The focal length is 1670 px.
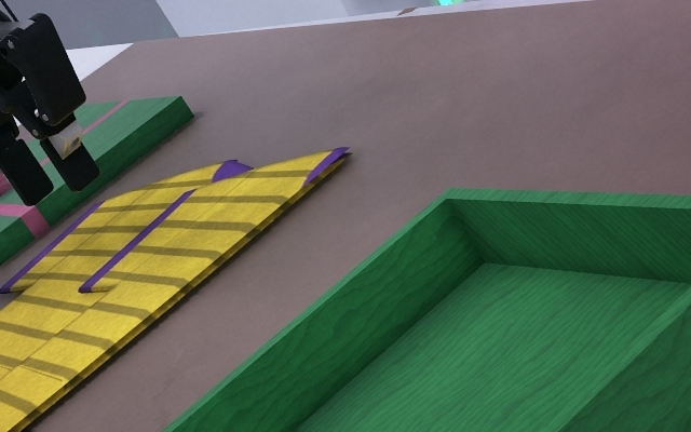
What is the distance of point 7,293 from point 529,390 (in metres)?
0.617

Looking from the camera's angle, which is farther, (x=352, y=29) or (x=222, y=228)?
(x=352, y=29)

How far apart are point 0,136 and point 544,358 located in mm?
493

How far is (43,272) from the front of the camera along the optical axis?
1.129m

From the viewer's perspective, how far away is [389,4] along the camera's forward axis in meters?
1.455

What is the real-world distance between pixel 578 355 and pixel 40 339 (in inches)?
18.49

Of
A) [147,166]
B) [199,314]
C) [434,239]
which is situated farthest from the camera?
[147,166]

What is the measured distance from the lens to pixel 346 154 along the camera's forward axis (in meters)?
0.988

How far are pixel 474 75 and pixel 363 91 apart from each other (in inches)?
4.84

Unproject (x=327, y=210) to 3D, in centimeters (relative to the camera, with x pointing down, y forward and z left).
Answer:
(-0.3, 93.3, 1.0)

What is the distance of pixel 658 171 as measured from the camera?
73.1 cm

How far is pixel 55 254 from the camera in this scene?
1154mm

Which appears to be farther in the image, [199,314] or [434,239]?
[199,314]

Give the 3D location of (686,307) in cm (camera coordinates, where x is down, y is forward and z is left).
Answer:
(2.9, 52.5, -10.7)

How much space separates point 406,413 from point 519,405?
6.0 cm

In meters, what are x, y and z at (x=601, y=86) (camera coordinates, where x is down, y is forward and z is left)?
(-0.067, 0.862, -0.132)

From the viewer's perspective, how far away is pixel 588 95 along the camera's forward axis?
0.862 m

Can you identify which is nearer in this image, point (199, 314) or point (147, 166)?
point (199, 314)

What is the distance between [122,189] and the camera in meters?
1.232

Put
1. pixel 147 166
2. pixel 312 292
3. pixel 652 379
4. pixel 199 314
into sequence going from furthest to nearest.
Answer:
1. pixel 147 166
2. pixel 199 314
3. pixel 312 292
4. pixel 652 379

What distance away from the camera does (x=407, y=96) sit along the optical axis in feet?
3.406

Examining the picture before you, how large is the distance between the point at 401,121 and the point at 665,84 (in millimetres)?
222

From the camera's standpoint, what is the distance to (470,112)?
943 millimetres
